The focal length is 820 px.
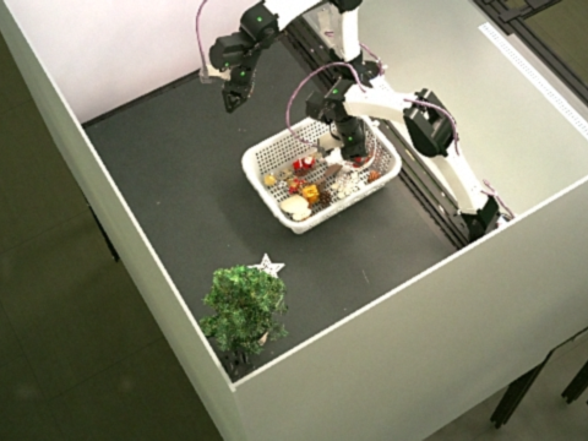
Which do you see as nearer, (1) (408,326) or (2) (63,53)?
(1) (408,326)

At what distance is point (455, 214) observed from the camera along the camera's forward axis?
6.863 feet

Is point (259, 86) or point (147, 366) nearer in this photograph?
point (259, 86)

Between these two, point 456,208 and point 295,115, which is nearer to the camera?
point 456,208

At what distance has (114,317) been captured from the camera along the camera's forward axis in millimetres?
2819

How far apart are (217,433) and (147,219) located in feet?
2.764

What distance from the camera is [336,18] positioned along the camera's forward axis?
6.741 ft

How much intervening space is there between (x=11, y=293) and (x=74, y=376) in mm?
403

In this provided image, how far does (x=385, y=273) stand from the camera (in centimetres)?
202.2

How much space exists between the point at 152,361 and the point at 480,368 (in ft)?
4.632

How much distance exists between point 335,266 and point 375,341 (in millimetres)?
944

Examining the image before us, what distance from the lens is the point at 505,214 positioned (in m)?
2.146

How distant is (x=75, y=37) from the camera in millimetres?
2092

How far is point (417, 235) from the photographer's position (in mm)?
2072

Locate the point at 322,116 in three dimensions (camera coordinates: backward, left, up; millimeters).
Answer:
(-1996, -71, 254)

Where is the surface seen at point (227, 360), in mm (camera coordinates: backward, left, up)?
(-941, 77, -161)

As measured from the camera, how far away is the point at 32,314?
2838 mm

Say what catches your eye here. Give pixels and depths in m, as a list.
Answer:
- light grey plastic basket (251, 163): 2.111 m
